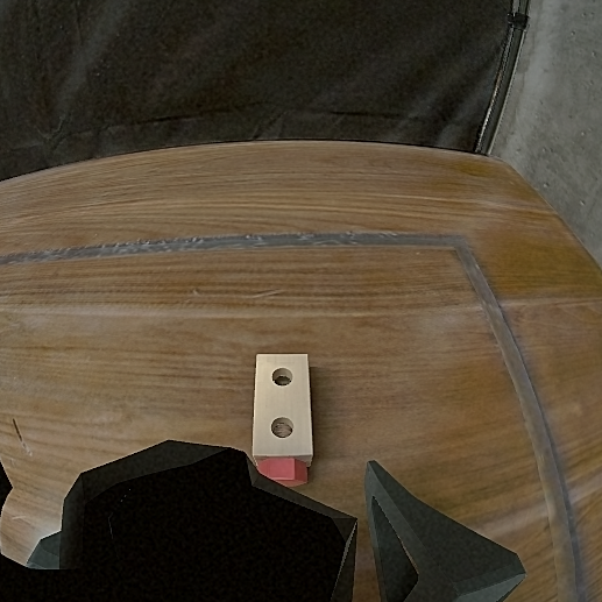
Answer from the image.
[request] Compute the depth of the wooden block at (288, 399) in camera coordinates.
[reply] 17.0 centimetres
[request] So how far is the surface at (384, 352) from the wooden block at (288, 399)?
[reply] 8.8 centimetres
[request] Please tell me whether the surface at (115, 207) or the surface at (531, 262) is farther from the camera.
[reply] the surface at (115, 207)
